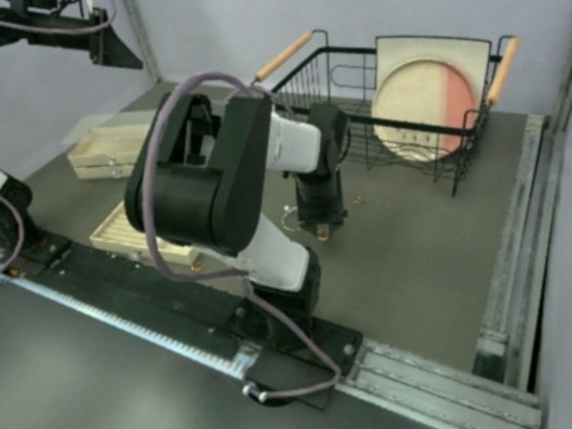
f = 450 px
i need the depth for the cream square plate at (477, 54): 84.5 centimeters
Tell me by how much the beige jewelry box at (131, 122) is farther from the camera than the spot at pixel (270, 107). 70.9 centimeters
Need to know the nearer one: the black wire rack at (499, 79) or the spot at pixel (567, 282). the spot at pixel (567, 282)
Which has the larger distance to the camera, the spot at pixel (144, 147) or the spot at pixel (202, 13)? the spot at pixel (202, 13)
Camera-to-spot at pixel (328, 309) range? 70.8 centimeters
